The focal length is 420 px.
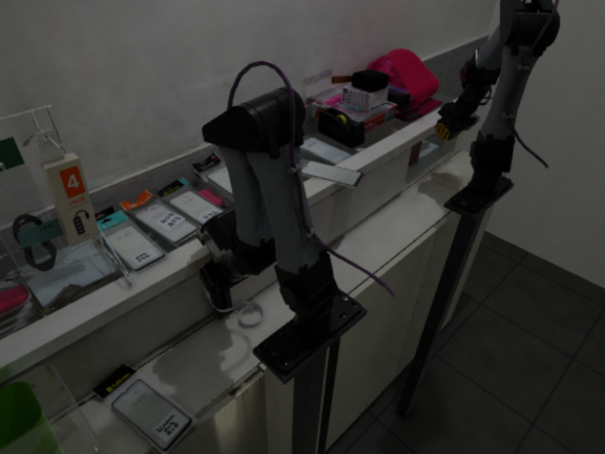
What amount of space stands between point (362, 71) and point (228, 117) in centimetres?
94.0

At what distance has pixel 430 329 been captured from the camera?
142.8 centimetres

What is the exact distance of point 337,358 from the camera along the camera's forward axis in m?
1.236

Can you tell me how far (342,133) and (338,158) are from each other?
0.095 metres

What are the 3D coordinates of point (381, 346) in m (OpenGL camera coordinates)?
(0.276, -0.417, -1.498)

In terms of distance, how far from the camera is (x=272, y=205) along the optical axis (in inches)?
24.07

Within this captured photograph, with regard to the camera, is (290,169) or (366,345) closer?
(290,169)

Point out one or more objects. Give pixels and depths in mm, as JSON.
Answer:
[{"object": "green plastic container", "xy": [1, 429], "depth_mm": 691}, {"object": "cream hanging box", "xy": [65, 168], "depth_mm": 720}, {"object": "pack", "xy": [140, 391], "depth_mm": 859}]

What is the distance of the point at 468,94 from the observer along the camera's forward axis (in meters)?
1.196

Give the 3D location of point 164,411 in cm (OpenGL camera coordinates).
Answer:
(-27.5, -36.6, -82.7)

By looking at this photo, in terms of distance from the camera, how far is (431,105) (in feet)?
5.077

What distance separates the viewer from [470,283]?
239.3 centimetres

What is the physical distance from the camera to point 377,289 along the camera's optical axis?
3.949 ft

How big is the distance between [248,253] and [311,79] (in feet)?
3.009

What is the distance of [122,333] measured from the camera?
0.849 meters

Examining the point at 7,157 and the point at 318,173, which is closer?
the point at 7,157

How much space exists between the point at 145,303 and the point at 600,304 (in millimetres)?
2387

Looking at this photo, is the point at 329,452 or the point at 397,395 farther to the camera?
the point at 397,395
